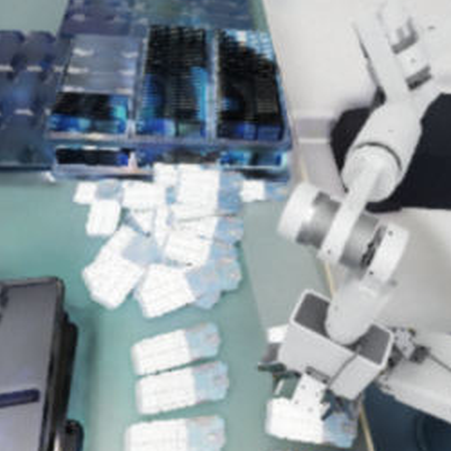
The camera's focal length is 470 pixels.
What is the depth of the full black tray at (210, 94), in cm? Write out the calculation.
Physical size ≈ 43.6 cm
Opposite edges: (57, 83), (283, 92)
Size in pixels = sqrt((283 - 57)^2 + (92 - 83)^2) = 226 px
Depth = focal length * physical size / size in pixels = 470 * 43.6 / 226 = 90.7 cm
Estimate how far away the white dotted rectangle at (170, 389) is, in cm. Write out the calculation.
Physical size ≈ 7.1 cm
Opposite edges: (140, 396), (194, 385)
Size in pixels = sqrt((194 - 140)^2 + (396 - 385)^2) = 55 px
Depth = focal length * physical size / size in pixels = 470 * 7.1 / 55 = 60.7 cm
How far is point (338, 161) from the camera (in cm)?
207.4
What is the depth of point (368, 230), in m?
0.35
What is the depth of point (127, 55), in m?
1.00
